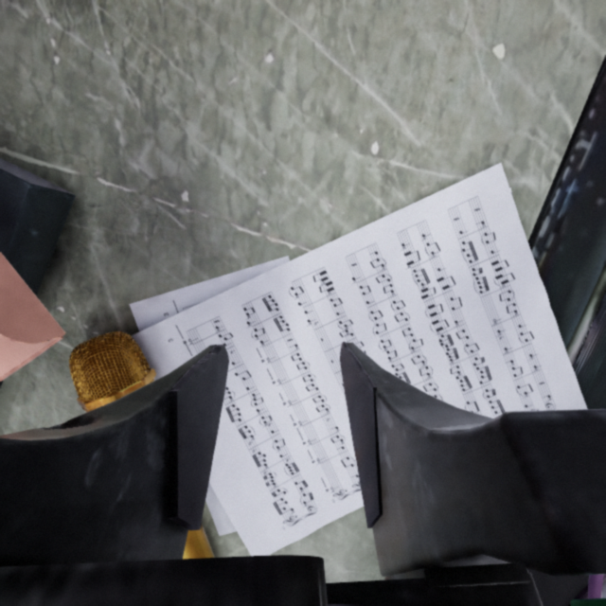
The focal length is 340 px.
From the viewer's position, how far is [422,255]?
0.253 meters

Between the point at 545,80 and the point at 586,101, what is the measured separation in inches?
1.41

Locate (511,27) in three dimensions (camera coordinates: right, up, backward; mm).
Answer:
(145, 191, -232)

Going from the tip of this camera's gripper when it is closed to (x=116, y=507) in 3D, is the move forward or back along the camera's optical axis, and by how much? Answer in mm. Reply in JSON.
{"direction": "back", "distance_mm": 73}

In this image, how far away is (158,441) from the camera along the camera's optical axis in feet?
0.289

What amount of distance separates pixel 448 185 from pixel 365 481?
21.9 cm

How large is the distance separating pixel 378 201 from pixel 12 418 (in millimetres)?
334

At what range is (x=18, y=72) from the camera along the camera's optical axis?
23.0 centimetres

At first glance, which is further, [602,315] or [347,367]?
[602,315]

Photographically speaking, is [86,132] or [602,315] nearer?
[86,132]

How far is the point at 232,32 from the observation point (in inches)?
9.03

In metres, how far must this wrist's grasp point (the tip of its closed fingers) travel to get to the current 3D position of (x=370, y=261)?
0.135

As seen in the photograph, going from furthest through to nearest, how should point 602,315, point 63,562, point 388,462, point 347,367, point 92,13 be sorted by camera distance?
point 602,315
point 92,13
point 347,367
point 388,462
point 63,562

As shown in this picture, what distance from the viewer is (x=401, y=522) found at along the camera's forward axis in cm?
7.4

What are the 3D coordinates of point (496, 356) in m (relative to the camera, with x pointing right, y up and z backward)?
(0.152, -0.042, -0.264)

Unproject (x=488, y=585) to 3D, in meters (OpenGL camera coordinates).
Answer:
(0.034, -0.052, -0.062)

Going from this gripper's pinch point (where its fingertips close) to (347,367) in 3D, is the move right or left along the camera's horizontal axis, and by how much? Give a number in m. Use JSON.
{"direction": "right", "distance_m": 0.027}

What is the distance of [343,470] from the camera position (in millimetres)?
277

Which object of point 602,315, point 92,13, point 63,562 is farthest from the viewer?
point 602,315

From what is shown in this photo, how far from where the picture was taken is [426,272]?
25.5 cm

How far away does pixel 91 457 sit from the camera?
0.199 ft

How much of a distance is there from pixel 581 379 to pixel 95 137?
0.413 m

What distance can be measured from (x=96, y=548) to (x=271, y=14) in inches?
11.56

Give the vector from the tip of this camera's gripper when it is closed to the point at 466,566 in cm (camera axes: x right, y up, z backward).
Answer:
(4.1, -3.3, 7.8)

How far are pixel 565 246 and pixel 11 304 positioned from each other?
1.128 ft

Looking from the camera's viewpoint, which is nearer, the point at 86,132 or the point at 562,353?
the point at 86,132

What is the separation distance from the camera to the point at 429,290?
0.845ft
